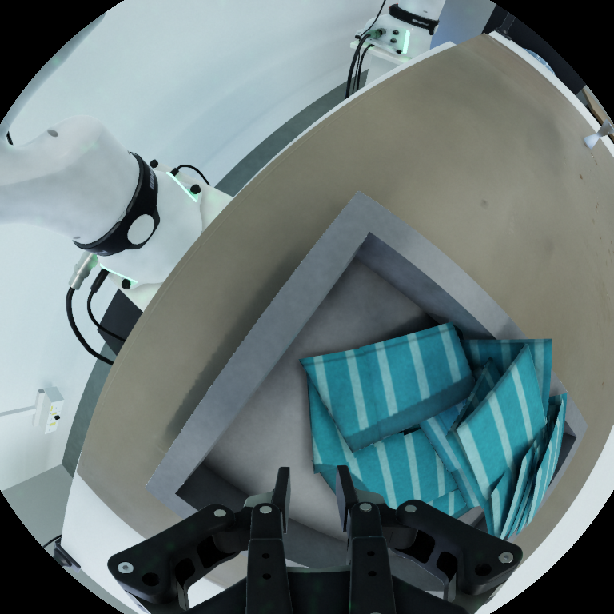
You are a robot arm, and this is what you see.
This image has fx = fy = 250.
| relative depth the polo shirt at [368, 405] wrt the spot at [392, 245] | 0.03 meters |
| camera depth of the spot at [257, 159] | 1.03 meters |
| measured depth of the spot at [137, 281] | 0.30 meters |
